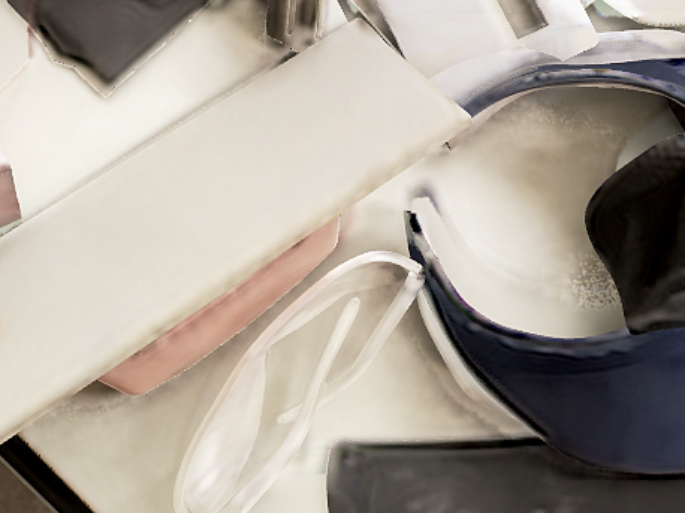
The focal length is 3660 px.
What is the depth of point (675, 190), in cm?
170.1
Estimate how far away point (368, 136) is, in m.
1.690
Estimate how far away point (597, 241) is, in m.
1.710
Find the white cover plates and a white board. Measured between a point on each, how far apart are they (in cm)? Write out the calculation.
White cover plates: at (427, 6), depth ≈ 176.2 cm
White board: at (207, 271), depth ≈ 166.8 cm
Gap in the image plane ≈ 16.7 cm
Depth gap = 176.2 - 166.8 = 9.4 cm
Straight-line distance = √(gap in the image plane² + depth gap²) = √(16.7² + 9.4²) = 19.2 cm
